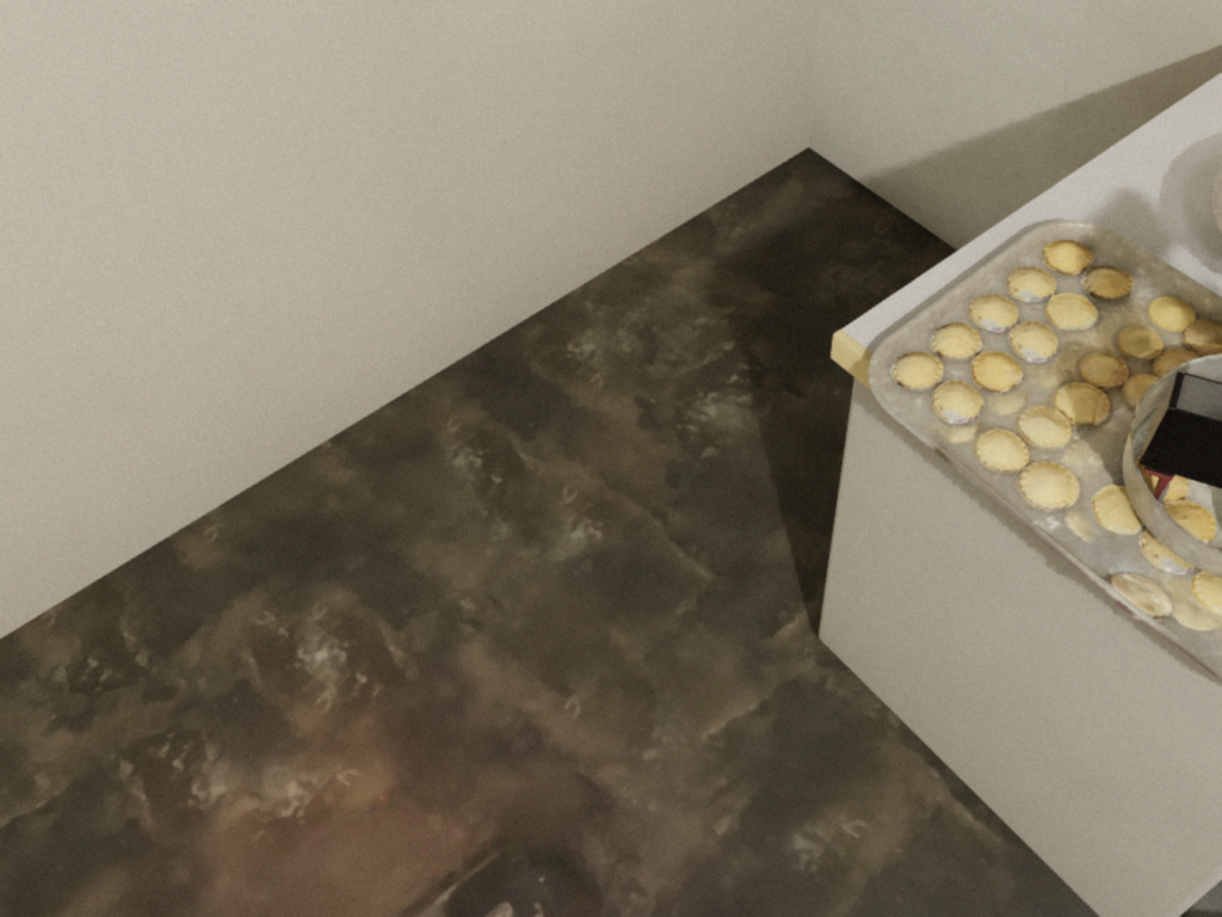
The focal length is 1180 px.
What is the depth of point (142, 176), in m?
1.737
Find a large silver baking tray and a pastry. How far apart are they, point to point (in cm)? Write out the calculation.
Large silver baking tray: at (1092, 455), depth ≈ 122.4 cm
Pastry: at (1055, 258), depth ≈ 138.0 cm
Offset in the image plane ≈ 23.2 cm
Depth offset = 138.0 - 122.4 = 15.6 cm
Straight-line distance = √(offset in the image plane² + depth offset²) = √(23.2² + 15.6²) = 28.0 cm
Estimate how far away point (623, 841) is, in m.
1.837
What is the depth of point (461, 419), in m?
2.355
